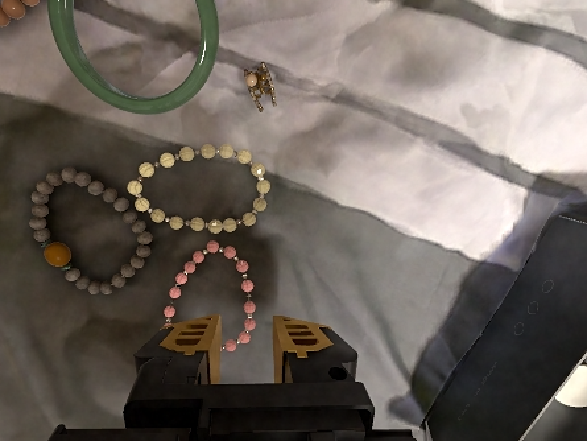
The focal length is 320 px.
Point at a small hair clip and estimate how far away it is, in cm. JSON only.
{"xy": [251, 79], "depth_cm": 16.1}
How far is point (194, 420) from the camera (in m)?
0.097
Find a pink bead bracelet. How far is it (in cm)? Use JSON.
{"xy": [232, 345], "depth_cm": 19.3}
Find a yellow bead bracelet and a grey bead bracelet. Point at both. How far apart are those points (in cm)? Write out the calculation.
Yellow bead bracelet: pixel (140, 206), depth ≈ 17.9 cm
Grey bead bracelet: pixel (60, 251), depth ≈ 18.4 cm
Offset across the image ≈ 5.3 cm
Depth offset = 18.4 - 17.9 = 0.5 cm
Straight-line distance = √(offset across the image² + depth offset²) = √(5.3² + 0.5²) = 5.3 cm
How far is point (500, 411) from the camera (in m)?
0.184
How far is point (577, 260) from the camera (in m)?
0.173
